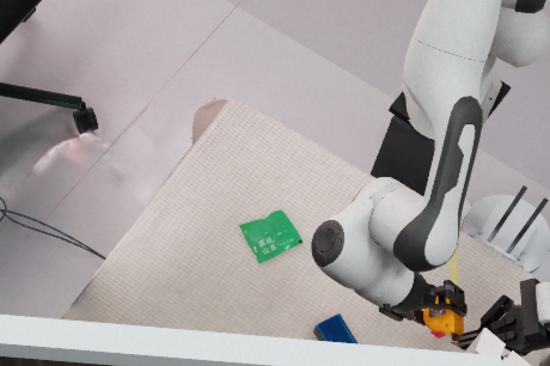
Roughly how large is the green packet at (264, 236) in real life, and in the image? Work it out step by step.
Actual size ≈ 9.7 cm
Edge pixels: (248, 245), (292, 223)
Size in pixels = sqrt((292 - 248)^2 + (245 - 223)^2) = 49 px
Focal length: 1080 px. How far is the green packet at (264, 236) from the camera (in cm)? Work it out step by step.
Distance = focal length * actual size / size in pixels = 1080 * 9.7 / 49 = 213.8 cm
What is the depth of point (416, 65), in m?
1.535
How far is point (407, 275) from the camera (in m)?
1.686
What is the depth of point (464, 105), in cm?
150.9
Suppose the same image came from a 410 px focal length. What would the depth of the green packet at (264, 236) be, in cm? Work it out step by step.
Distance = focal length * actual size / size in pixels = 410 * 9.7 / 49 = 81.2 cm
